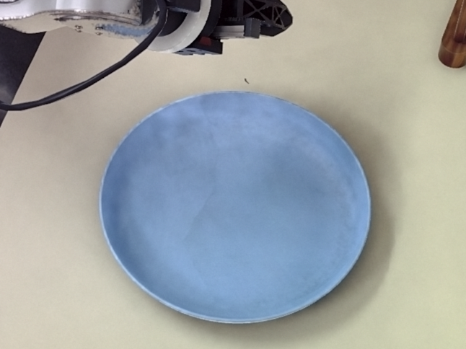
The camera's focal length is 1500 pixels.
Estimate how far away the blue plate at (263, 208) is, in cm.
106.3
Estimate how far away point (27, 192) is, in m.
1.083
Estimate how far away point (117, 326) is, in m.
1.032
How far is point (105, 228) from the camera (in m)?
1.037
